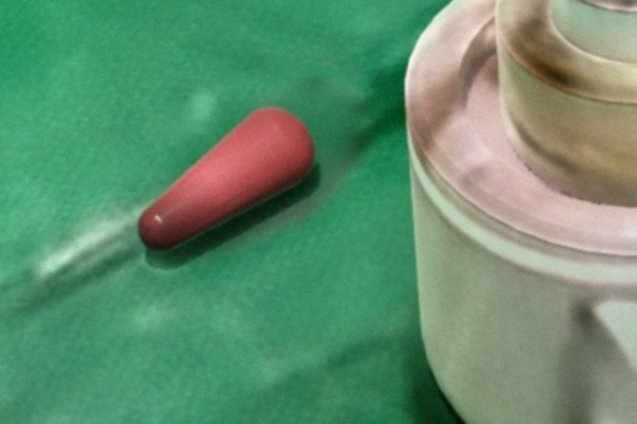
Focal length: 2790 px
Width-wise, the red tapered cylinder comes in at 0.012 m.
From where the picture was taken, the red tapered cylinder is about 0.462 m away.
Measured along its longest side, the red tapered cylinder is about 0.033 m.
